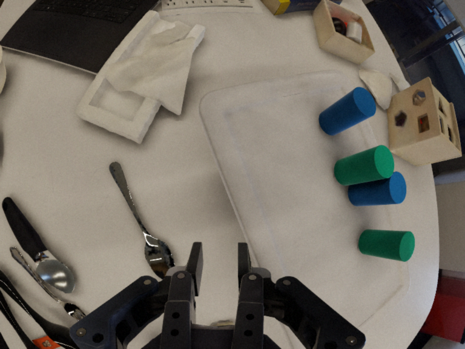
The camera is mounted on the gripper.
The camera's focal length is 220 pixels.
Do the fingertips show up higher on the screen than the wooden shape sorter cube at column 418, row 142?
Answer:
No.
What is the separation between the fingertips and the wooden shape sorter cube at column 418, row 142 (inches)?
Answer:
The gap between the jaw tips and the wooden shape sorter cube at column 418, row 142 is about 17.0 inches.
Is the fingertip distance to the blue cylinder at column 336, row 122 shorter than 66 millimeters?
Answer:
no
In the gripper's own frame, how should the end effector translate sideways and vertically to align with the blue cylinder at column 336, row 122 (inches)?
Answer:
The sideways and vertical offset from the gripper's axis to the blue cylinder at column 336, row 122 is 4.3 inches right and 3.8 inches up.
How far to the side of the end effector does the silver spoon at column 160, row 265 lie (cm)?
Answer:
To be in line with the silver spoon at column 160, row 265, the fingertips should slide 8.8 centimeters left.
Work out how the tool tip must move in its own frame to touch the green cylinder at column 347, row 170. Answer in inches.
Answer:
The fingertips will meet the green cylinder at column 347, row 170 after a gripper-frame move of 4.7 inches right, 2.1 inches up and 1.9 inches forward.
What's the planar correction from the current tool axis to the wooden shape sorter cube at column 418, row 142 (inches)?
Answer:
To center the wooden shape sorter cube at column 418, row 142 on the tool axis, the gripper moves 14.9 inches right and 3.0 inches up.
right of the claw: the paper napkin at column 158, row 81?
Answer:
no
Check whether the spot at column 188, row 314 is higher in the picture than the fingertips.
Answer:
No.
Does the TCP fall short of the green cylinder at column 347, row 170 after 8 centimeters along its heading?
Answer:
no
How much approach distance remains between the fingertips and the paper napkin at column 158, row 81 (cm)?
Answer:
The remaining forward travel before the fingers are even with the paper napkin at column 158, row 81 is 16.1 centimeters.
